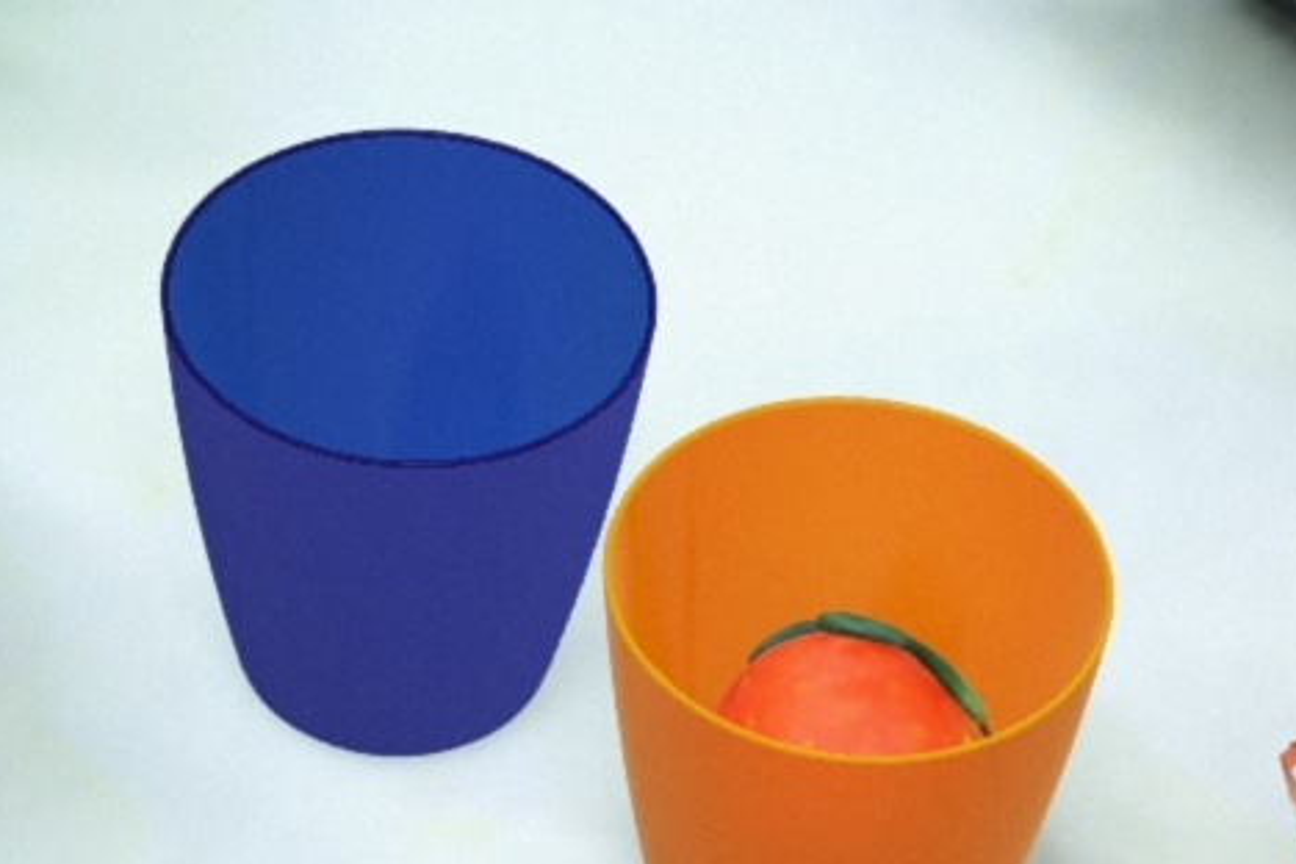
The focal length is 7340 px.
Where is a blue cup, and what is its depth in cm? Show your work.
Pixel: (419, 483)
Edges: (408, 127), (408, 756)
Size in the image = 756 − 127 = 629 px
Actual size ≈ 10.1 cm
Distance from the camera = focal length × actual size / size in the image = 7340 × 10.1 / 629 = 117.9 cm
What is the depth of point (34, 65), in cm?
129.8
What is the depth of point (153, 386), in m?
1.242
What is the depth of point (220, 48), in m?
1.305
